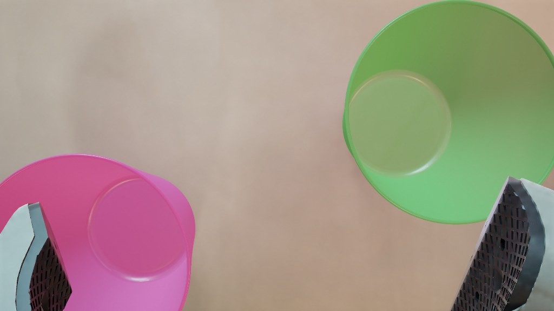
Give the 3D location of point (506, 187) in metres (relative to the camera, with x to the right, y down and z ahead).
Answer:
(0.045, 0.006, 0.095)

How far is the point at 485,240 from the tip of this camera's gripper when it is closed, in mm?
56

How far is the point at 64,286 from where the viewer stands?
115 millimetres

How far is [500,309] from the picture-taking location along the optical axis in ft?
0.287

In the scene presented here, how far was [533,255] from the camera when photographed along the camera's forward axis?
0.081 meters

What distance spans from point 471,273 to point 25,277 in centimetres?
9.7

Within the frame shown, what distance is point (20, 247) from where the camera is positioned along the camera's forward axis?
0.337 ft

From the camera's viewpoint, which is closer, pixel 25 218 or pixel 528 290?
pixel 528 290

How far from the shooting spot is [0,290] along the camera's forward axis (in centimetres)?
9.5

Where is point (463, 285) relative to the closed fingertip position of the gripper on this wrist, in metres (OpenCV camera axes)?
(0.047, 0.022, -0.017)

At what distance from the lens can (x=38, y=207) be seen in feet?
0.370

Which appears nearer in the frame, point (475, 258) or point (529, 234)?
point (529, 234)

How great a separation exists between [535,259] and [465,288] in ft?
0.119

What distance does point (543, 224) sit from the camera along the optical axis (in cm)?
8.4

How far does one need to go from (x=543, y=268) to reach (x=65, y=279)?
10.2 centimetres

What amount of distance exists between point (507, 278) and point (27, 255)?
0.097 metres

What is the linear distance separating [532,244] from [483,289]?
26 mm

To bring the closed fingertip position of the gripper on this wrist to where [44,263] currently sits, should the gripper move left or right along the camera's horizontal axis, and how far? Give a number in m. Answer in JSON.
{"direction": "left", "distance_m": 0.048}

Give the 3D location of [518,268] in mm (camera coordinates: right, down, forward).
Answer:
(43, 20, 85)

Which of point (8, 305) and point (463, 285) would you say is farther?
point (463, 285)

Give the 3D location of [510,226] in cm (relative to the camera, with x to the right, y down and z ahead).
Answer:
(4.5, 1.4, 9.2)

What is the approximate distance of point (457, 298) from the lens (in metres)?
0.119

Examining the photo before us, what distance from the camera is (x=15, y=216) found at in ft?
0.361
